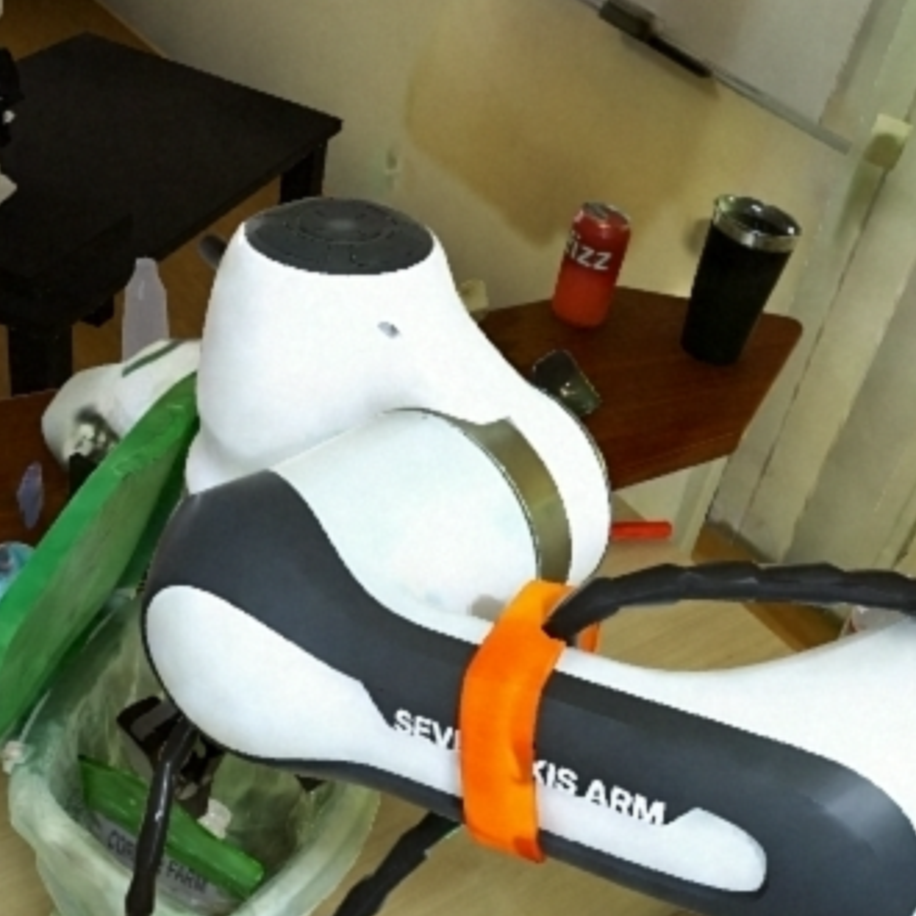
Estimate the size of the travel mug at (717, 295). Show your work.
Real span ≈ 19.1 cm
Opposite edges: (688, 354), (766, 202)
Apparent span = √((766 − 688)² + (354 − 202)²) = 171 px
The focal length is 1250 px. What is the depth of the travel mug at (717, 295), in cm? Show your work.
Depth = focal length × real span / apparent span = 1250 × 19.1 / 171 = 139.6 cm
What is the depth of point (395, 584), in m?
0.38
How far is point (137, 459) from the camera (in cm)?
65.4
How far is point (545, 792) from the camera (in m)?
0.34
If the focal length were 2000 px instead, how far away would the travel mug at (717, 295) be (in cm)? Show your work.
Depth = focal length × real span / apparent span = 2000 × 19.1 / 171 = 223.4 cm
